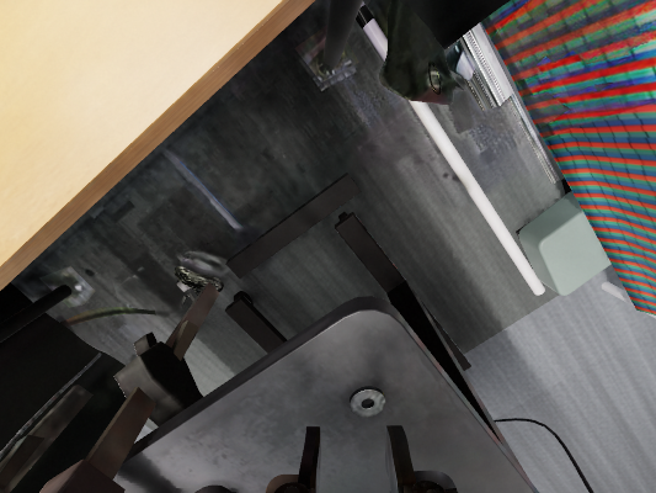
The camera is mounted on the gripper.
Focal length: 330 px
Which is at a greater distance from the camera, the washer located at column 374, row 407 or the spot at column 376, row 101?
the spot at column 376, row 101
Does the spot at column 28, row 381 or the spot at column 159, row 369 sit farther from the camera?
the spot at column 28, row 381
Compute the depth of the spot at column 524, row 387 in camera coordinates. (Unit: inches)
50.0 inches
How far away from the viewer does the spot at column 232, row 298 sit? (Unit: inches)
43.5 inches
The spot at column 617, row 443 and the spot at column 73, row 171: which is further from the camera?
the spot at column 617, row 443
